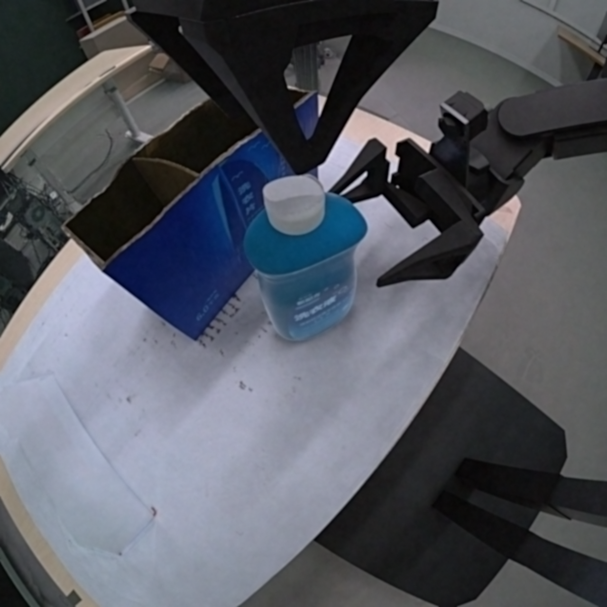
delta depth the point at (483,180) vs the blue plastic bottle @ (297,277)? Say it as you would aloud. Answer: four centimetres
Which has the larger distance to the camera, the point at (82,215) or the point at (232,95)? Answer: the point at (82,215)
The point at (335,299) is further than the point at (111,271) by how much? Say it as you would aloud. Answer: eight centimetres
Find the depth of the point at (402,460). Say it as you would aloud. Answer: sixty-one centimetres
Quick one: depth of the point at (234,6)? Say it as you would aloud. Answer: three centimetres
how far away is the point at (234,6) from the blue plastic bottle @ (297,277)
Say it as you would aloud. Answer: sixteen centimetres
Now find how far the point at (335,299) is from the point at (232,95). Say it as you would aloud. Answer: eighteen centimetres
